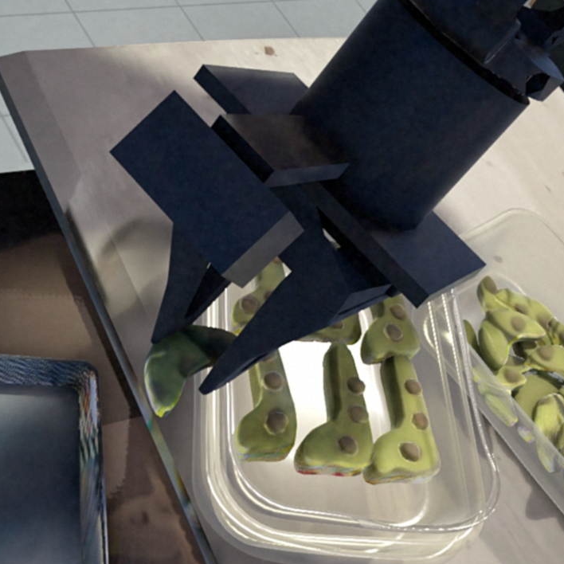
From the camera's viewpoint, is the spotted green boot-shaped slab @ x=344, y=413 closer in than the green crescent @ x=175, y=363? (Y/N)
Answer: N.
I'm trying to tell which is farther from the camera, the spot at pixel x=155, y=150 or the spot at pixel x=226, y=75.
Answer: The spot at pixel x=226, y=75.
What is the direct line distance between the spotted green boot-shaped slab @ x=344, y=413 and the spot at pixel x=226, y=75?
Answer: 178 mm.
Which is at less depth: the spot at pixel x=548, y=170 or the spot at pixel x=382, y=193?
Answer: The spot at pixel x=382, y=193.
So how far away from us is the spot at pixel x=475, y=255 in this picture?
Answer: 326 mm.
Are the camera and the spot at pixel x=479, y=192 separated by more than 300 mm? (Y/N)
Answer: Y.
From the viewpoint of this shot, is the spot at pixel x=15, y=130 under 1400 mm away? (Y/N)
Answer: N.
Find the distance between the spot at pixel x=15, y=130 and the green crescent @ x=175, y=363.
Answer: 1856 mm.
